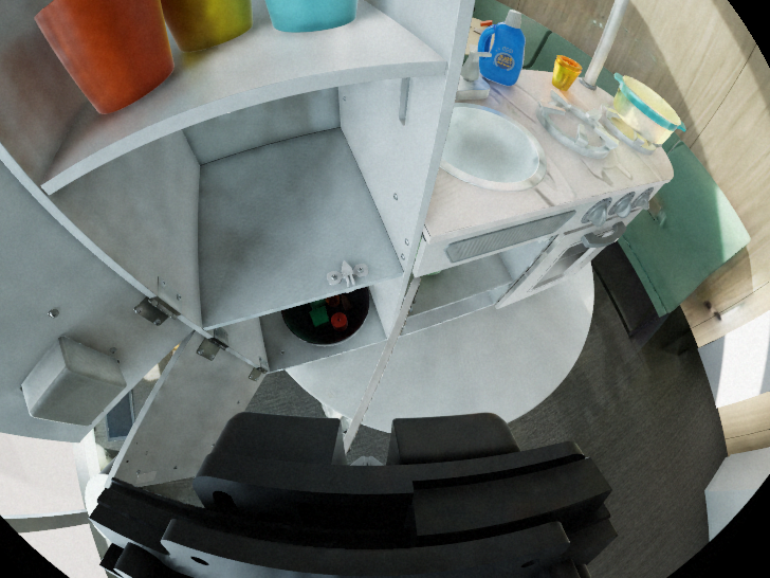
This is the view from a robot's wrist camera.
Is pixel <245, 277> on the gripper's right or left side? left
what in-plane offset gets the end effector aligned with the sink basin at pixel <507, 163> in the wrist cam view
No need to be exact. right by 19 centimeters and up by 17 centimeters
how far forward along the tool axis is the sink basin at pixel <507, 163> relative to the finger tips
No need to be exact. 30 centimeters
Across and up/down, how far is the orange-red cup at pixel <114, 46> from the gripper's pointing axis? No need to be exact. left by 13 centimeters and up by 22 centimeters
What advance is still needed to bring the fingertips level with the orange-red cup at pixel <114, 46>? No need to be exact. 1 centimeter
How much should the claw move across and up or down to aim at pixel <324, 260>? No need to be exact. left by 5 centimeters and up by 5 centimeters
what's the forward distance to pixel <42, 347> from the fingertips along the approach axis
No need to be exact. 2 centimeters
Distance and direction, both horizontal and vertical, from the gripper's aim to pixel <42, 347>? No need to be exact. left by 27 centimeters and up by 3 centimeters
